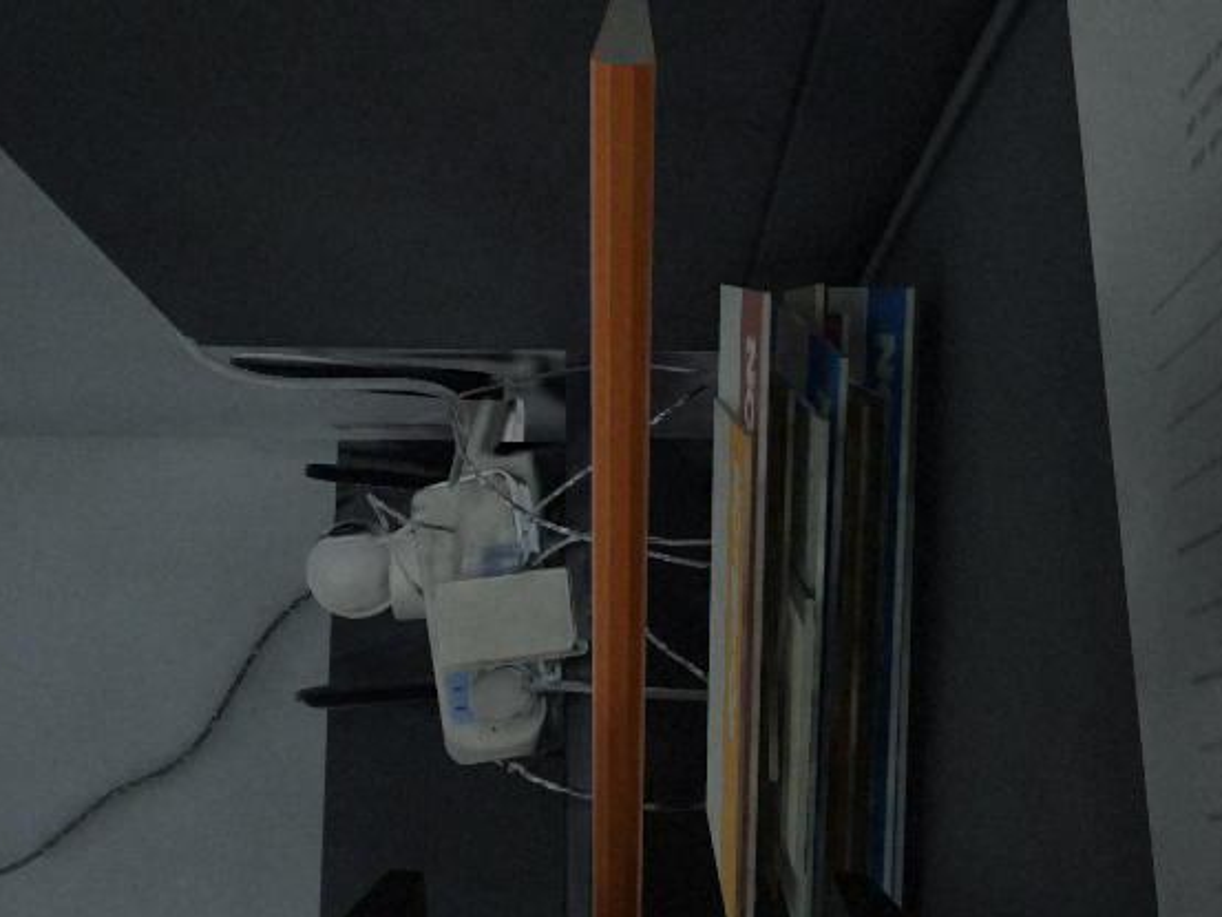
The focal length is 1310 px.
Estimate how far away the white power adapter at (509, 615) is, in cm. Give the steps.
True size ≈ 5.2 cm
Endpoints: (504, 575), (516, 662)
Size in pixels = √((516 - 504)² + (662 - 575)²) = 88 px
Distance = focal length × true size / size in pixels = 1310 × 5.2 / 88 = 77.4 cm
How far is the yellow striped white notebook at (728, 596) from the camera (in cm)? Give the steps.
True size ≈ 19.6 cm
Endpoints: (722, 890), (733, 413)
Size in pixels = √((733 - 722)² + (890 - 413)²) = 477 px
Distance = focal length × true size / size in pixels = 1310 × 19.6 / 477 = 53.8 cm
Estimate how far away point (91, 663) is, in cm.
114.2
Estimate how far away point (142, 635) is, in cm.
114.8
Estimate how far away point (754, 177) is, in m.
0.525
